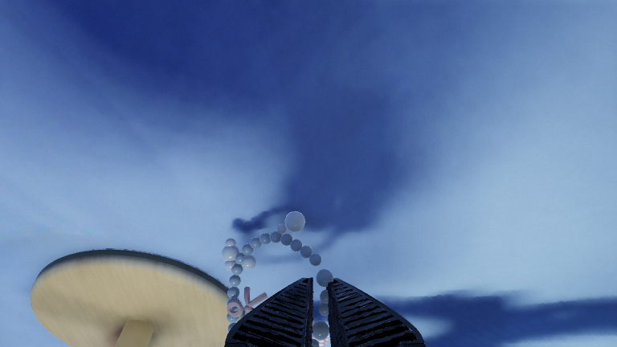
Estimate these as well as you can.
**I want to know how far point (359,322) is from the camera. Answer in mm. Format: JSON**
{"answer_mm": 114}

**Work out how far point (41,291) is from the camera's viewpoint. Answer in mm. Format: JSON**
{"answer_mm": 206}

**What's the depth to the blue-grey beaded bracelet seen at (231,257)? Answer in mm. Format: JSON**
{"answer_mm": 163}

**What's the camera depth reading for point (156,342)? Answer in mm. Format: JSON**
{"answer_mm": 245}

